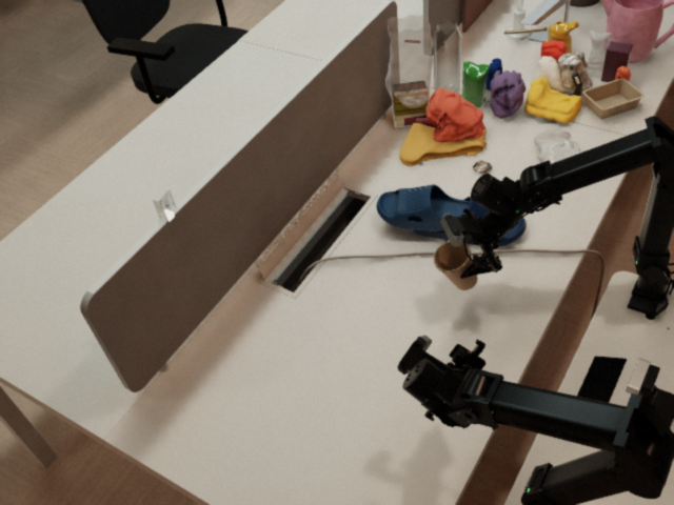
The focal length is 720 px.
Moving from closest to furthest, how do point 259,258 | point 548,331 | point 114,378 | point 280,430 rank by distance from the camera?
point 280,430
point 114,378
point 259,258
point 548,331

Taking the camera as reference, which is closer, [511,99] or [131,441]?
[131,441]

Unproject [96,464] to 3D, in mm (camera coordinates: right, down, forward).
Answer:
(-774, 682, 2330)

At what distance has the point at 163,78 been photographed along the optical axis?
2965 mm

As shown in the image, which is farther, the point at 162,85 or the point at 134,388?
the point at 162,85

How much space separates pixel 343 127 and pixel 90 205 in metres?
0.750

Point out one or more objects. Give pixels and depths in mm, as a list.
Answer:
- tall bag [416, 77]: 2007 mm
- cable hatch lid [317, 208]: 1900 mm
- red cloth [444, 103]: 1979 mm
- clear container [442, 57]: 2092 mm
- stand [552, 4]: 2221 mm
- yellow towel [558, 109]: 2050 mm

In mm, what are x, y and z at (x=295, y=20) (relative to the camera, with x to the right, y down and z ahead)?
(-151, -842, 2627)

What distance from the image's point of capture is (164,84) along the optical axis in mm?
2932

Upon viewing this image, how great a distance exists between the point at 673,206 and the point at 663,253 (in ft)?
0.428

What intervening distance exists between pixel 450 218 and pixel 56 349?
96.5cm

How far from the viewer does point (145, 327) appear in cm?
150.9

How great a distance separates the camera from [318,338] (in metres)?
1.639

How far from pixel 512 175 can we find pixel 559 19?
31.89 inches

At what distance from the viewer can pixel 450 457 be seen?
55.43 inches

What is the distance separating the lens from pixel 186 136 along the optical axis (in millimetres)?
2220

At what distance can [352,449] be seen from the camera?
4.731 ft

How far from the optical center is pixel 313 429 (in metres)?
1.482
